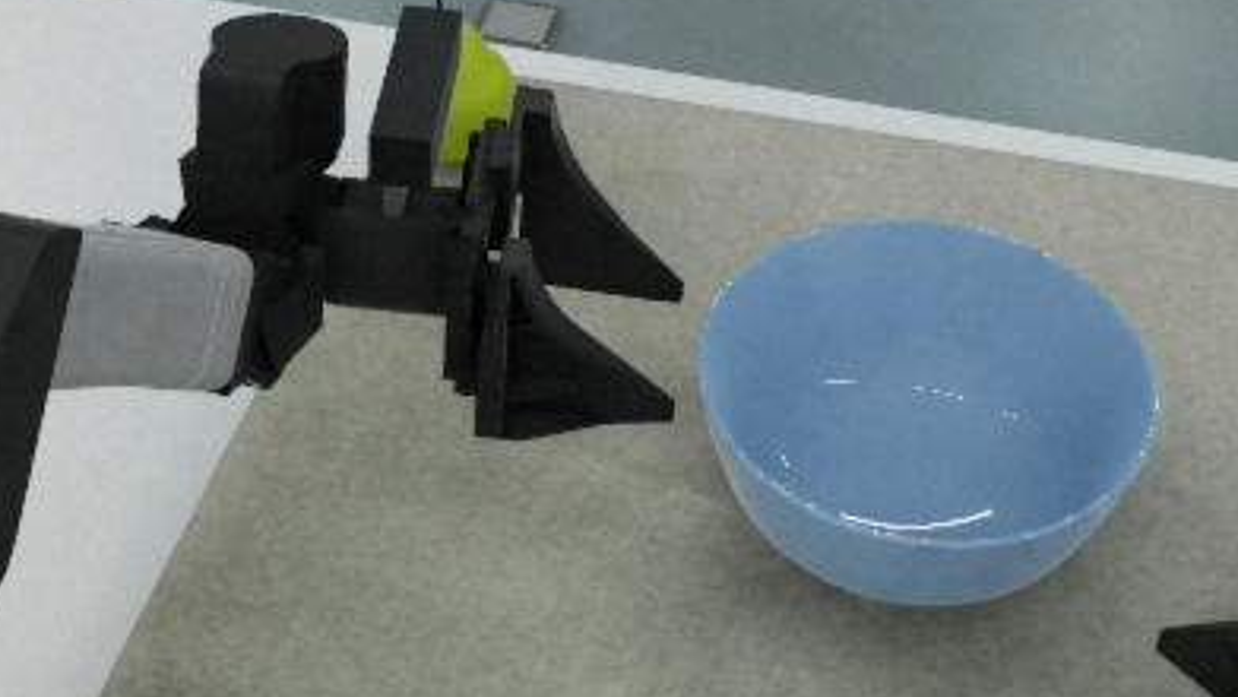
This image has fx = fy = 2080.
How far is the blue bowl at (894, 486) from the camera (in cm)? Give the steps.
True span ≈ 19.7 cm
Edge pixels: (702, 411), (1158, 411)
Span in pixels = 1158 - 702 = 456 px
Distance = focal length * true span / span in pixels = 2080 * 19.7 / 456 = 89.9 cm
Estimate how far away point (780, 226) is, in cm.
110.2
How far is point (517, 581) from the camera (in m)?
0.910
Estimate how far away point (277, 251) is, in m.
0.866
